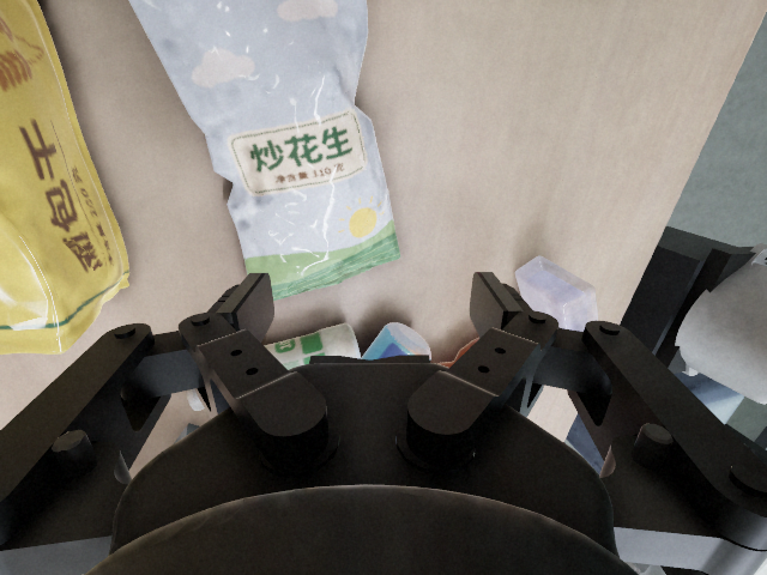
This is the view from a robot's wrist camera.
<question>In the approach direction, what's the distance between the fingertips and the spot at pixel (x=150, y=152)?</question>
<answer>6.2 cm.</answer>
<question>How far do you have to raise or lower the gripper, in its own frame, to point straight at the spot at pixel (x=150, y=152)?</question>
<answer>Up 5.2 cm.</answer>
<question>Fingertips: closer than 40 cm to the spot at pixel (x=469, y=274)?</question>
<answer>Yes.</answer>
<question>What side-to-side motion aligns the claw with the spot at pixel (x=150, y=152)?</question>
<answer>Left 11.9 cm.</answer>
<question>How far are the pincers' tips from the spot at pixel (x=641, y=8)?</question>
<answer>28.0 cm.</answer>
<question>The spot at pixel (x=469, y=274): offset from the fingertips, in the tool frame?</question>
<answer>Right 8.0 cm, down 5.0 cm, forward 13.3 cm.</answer>
